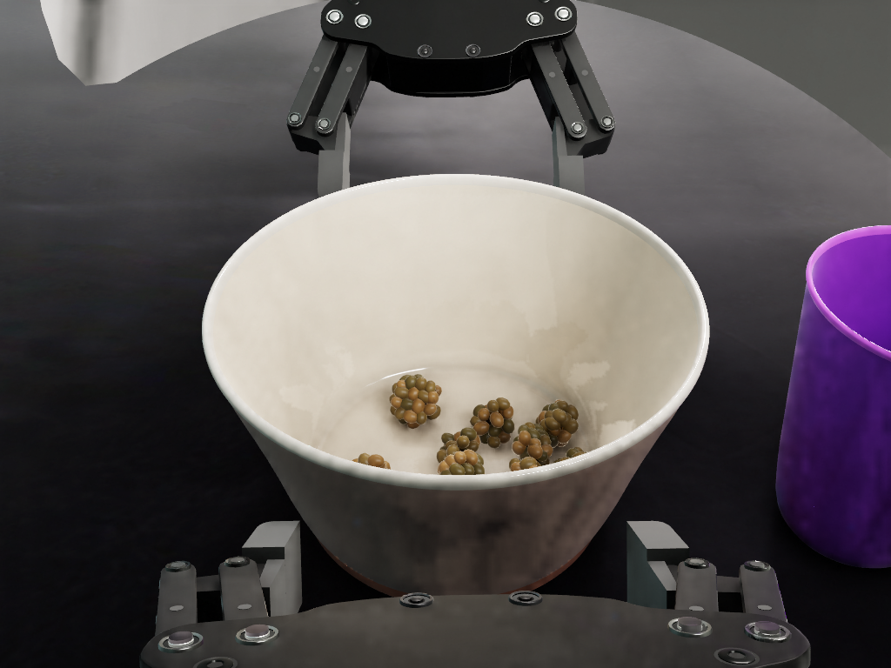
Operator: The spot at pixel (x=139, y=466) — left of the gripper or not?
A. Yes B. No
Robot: A.
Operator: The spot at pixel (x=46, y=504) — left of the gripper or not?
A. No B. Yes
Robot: B.
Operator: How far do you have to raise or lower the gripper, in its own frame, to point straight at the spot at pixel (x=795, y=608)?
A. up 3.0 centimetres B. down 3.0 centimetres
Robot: B.
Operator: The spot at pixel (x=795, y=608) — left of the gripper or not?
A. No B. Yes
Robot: A.
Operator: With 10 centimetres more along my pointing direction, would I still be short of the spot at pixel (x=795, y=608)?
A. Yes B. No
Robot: B.
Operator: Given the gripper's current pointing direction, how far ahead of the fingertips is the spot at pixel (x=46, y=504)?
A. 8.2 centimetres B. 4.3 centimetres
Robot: A.
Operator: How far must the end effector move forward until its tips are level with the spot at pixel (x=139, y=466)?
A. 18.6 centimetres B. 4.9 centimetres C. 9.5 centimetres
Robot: C.
